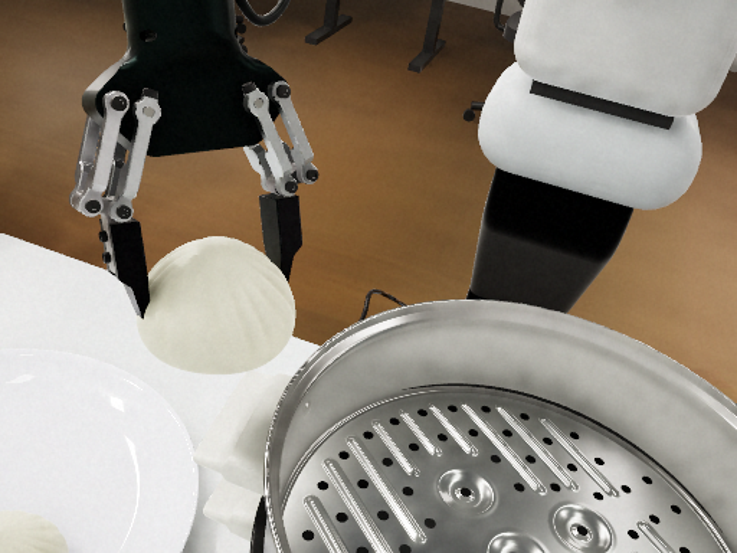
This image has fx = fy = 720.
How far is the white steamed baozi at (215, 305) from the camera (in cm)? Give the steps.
True size: about 7.0 cm
Edges: (148, 305), (295, 305)
Size in the image = 295 - 148 = 147 px
Depth = focal length * true size / size in the image = 720 * 7.0 / 147 = 34.3 cm
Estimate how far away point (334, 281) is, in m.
2.140
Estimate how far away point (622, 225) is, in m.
0.839
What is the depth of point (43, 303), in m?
0.735
